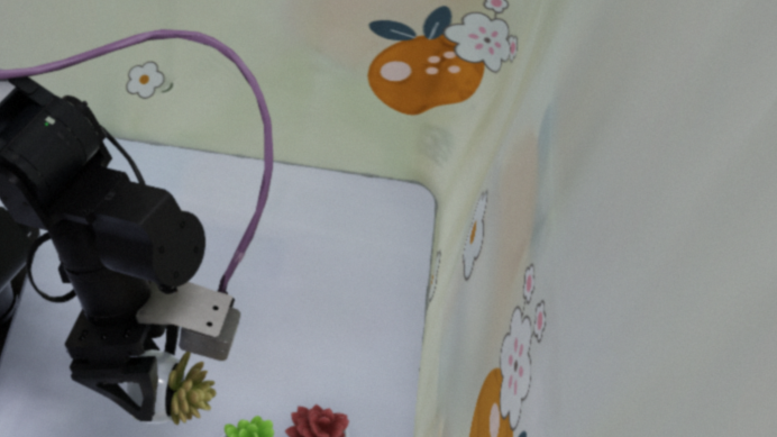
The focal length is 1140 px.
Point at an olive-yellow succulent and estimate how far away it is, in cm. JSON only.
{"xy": [192, 390], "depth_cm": 97.8}
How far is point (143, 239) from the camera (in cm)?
81.3
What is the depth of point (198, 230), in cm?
84.9
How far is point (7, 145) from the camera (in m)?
0.797
